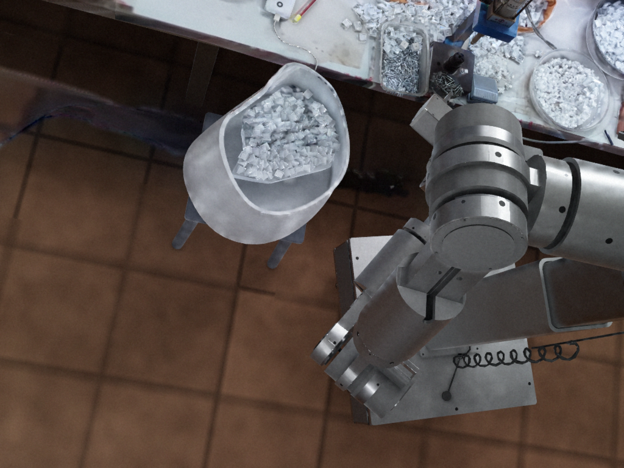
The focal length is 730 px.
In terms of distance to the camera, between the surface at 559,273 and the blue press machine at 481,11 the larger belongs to the blue press machine at 481,11.
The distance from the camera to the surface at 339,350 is 1.1 metres.
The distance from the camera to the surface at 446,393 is 2.0 metres.
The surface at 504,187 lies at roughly 0.8 metres from the camera.
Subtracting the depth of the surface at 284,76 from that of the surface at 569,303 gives -0.5 metres.
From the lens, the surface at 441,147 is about 0.9 metres away.
